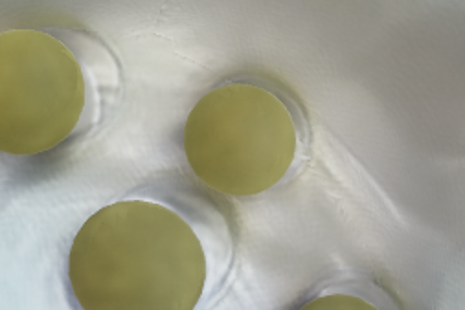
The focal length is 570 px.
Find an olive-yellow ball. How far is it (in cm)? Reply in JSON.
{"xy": [241, 132], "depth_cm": 15.4}
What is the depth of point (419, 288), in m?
0.168
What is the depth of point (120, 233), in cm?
13.3
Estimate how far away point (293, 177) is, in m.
0.185
